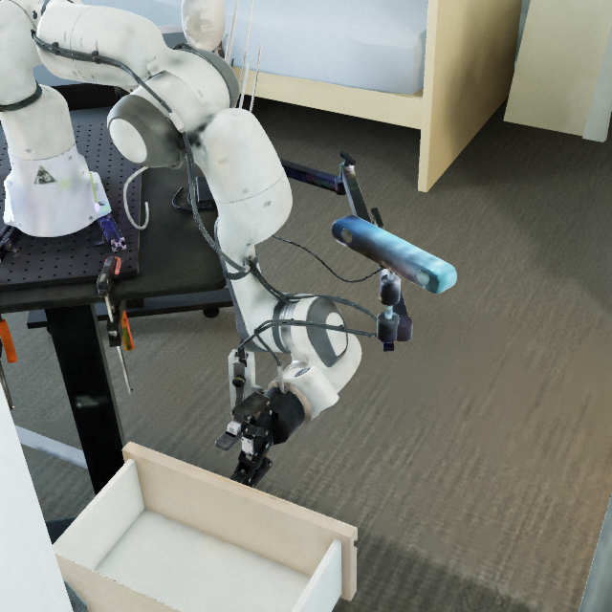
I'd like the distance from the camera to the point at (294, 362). Approx. 1.41 m.
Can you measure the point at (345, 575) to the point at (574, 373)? Approx. 1.39 m.
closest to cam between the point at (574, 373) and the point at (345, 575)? The point at (345, 575).
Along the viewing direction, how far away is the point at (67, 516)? Approx. 2.08 m.
